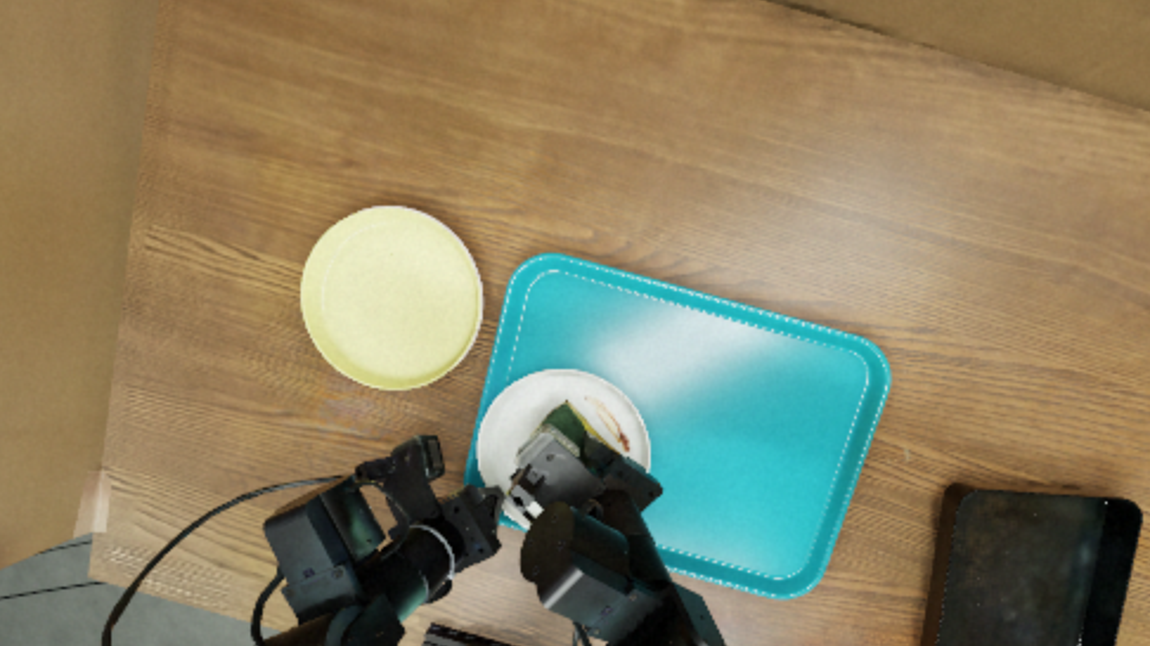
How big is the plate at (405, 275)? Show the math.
Actual size: about 18.4 cm
Edges: (326, 234), (456, 364)
Size in the image = sqrt((456 - 326)^2 + (364 - 234)^2) = 184 px
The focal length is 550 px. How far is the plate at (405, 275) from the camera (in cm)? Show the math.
Depth = focal length * actual size / size in the image = 550 * 18.4 / 184 = 55.0 cm
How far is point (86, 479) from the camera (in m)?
0.62
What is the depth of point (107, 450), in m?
0.63
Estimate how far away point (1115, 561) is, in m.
0.57
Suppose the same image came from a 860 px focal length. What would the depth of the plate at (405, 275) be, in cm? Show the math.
Depth = focal length * actual size / size in the image = 860 * 18.4 / 184 = 86.0 cm
